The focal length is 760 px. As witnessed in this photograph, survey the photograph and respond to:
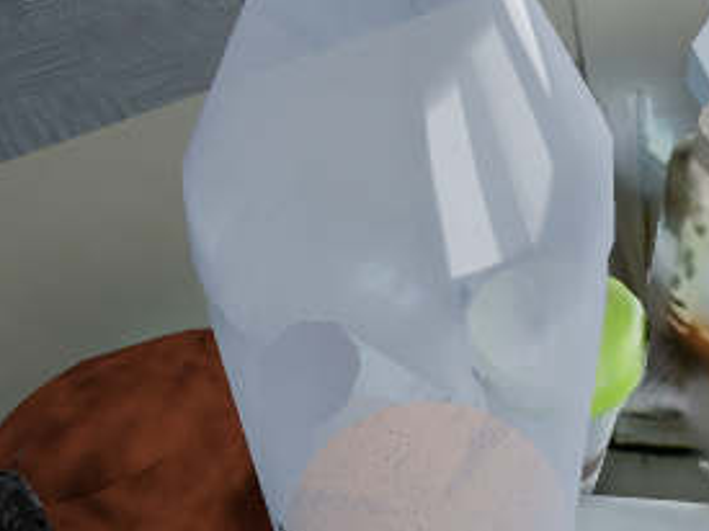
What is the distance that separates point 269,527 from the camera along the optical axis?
0.671 ft

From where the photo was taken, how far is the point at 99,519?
0.580ft

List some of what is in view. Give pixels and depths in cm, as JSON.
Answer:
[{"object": "translucent bottle", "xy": [467, 271], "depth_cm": 8.5}]

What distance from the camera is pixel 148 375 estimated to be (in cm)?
19.3

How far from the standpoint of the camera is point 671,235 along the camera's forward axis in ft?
1.430

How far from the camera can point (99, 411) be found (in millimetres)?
185

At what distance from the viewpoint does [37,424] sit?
18.5 cm

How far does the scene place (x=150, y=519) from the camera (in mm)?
179
